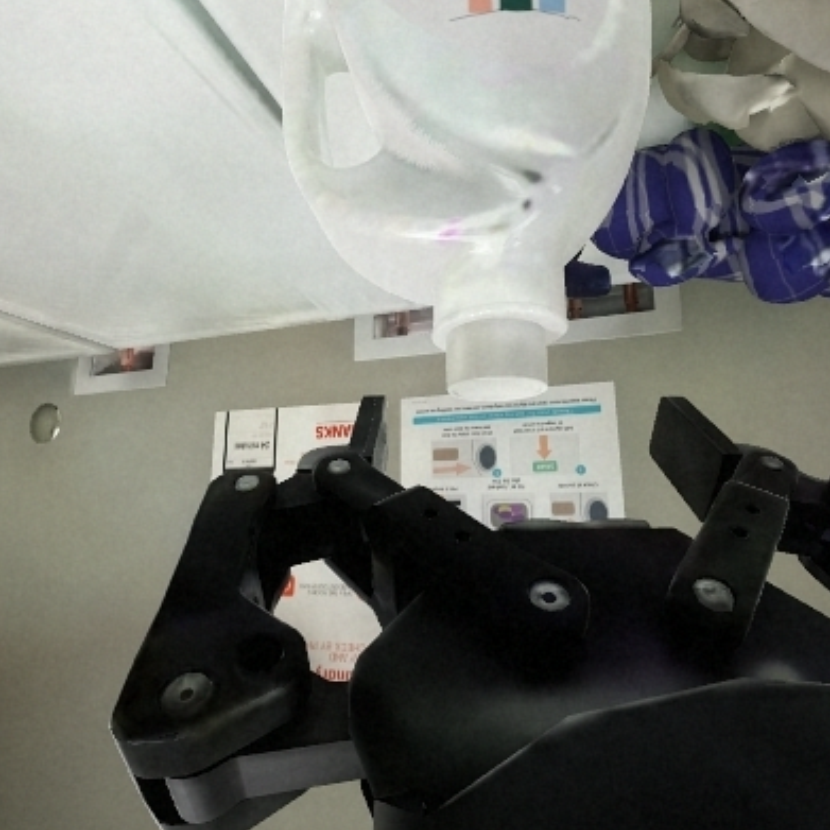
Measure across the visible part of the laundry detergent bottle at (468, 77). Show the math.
Physical span: about 17.9 cm
Edges: (282, 77), (649, 77)
Span in pixels = 649 - 282 = 367 px
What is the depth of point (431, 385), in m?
1.009
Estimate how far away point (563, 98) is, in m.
0.206
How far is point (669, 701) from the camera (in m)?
0.044
